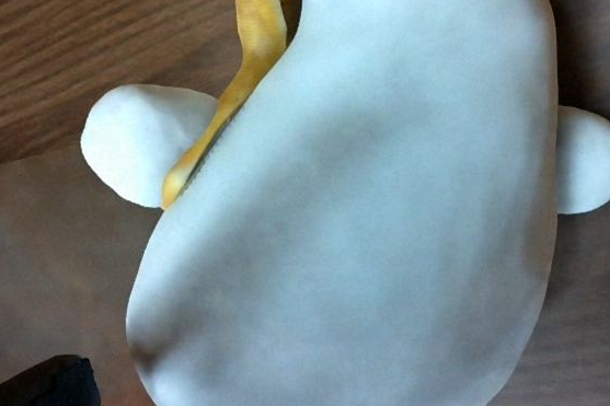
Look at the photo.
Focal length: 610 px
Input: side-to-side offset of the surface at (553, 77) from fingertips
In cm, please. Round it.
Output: Right by 3 cm.
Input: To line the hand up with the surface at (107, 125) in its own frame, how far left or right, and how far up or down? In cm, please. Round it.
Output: Left by 4 cm and up by 4 cm.
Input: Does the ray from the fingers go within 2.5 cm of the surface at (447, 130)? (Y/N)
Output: N.
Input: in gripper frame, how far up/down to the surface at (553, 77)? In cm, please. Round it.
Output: Up by 4 cm.
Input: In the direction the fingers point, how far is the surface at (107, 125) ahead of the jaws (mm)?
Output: Around 20 mm.
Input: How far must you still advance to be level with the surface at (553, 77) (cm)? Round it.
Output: Around 3 cm.
